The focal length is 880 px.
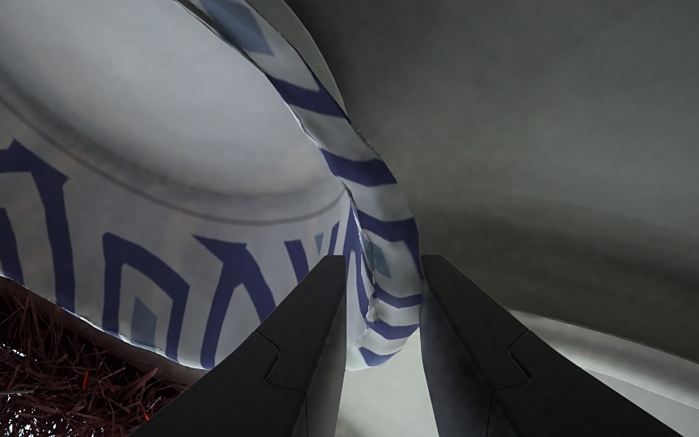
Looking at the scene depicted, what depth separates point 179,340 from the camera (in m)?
0.220

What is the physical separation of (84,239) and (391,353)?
0.096 m

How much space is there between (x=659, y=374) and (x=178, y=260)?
118 mm

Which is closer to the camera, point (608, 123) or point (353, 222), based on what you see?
point (608, 123)

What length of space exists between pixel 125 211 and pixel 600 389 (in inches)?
5.98

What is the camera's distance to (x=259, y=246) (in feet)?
0.708

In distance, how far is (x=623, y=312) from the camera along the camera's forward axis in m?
0.202

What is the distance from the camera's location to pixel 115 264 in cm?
22.7

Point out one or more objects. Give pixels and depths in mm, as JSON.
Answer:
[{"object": "red tinsel garland", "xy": [68, 365], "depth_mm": 366}]

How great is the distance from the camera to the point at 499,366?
115 mm

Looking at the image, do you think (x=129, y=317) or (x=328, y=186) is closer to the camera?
(x=328, y=186)

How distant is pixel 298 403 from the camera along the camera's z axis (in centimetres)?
10.6

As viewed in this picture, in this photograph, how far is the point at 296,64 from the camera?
0.119 m

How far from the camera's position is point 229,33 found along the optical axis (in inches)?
4.63

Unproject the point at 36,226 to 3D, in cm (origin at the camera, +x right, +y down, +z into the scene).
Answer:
(-8.0, 0.2, 22.6)

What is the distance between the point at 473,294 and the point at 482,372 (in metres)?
0.027

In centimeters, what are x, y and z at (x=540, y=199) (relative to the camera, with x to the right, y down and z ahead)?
(3.9, -0.4, 18.1)

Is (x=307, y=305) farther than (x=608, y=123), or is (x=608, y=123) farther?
(x=608, y=123)
